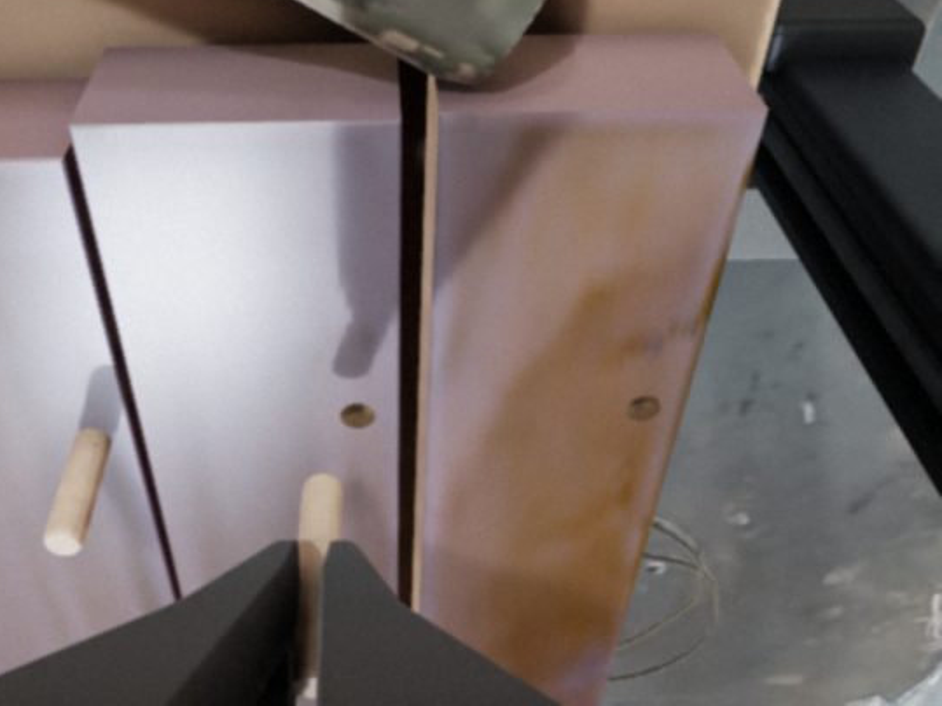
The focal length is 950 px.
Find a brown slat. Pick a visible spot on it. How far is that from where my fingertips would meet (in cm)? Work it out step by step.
Where the fingertips would meet: pixel (315, 586), depth ≈ 11.9 cm
Brown slat: pixel (595, 273), depth ≈ 12.8 cm
Ahead = object depth - fingertip depth = 12.8 - 11.9 = 0.9 cm
Right of the fingertips ≈ 3.7 cm
Down from the fingertips ≈ -4.0 cm
Total distance = sqrt(ahead^2 + right^2 + down^2) = sqrt(0.9^2 + 3.7^2 + (-4.0)^2) = 5.5 cm
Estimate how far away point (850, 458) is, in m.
1.504
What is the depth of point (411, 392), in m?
0.173
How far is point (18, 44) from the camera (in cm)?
13.0
